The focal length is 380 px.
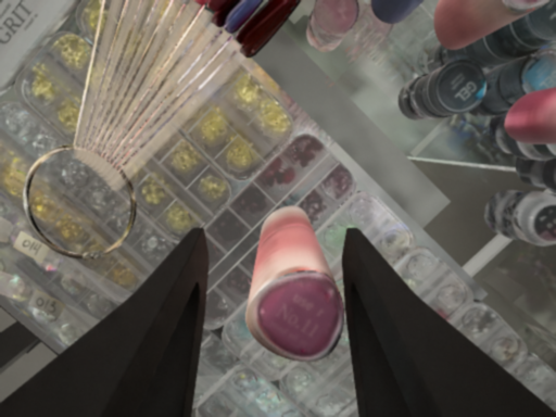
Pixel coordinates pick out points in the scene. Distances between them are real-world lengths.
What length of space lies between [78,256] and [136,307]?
0.140 m

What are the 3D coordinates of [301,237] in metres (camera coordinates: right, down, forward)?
(0.008, 0.009, 0.126)

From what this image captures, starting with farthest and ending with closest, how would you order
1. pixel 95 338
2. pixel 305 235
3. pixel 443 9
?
1. pixel 443 9
2. pixel 305 235
3. pixel 95 338

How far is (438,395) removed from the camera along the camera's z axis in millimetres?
53

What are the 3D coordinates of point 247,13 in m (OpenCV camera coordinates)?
(-0.014, -0.085, 0.168)

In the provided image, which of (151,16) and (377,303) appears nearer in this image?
(377,303)

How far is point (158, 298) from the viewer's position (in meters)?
0.075

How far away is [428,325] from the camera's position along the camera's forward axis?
6.7cm

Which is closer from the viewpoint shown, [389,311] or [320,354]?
[389,311]

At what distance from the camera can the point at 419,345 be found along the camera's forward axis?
62mm

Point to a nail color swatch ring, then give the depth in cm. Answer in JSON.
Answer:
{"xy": [127, 101], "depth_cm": 17.5}

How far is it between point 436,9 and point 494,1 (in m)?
0.048

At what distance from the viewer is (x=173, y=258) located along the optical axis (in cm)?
8.9

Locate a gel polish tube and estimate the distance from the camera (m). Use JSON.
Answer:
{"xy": [278, 217], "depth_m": 0.168}

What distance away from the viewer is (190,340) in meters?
0.096

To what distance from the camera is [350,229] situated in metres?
0.104

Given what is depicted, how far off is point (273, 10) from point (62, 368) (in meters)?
0.159

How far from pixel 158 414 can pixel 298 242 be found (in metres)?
0.059

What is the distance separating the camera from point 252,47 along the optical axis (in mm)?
172
